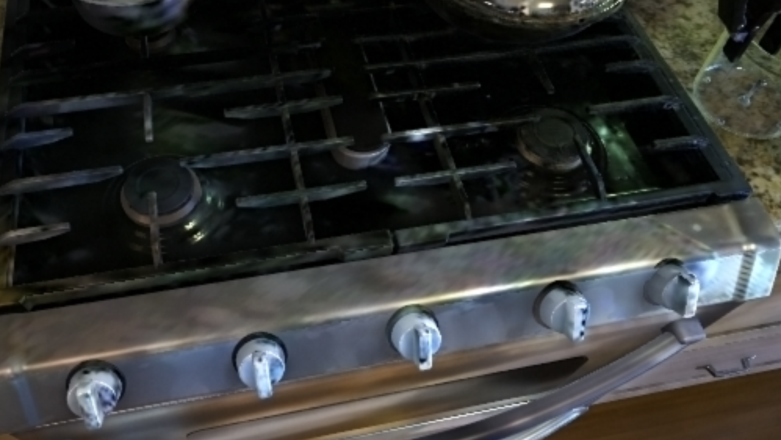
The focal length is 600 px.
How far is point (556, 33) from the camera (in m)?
0.632
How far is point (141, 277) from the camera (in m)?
0.532
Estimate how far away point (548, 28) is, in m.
0.610
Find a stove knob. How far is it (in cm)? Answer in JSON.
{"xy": [669, 293], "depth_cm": 55.7}
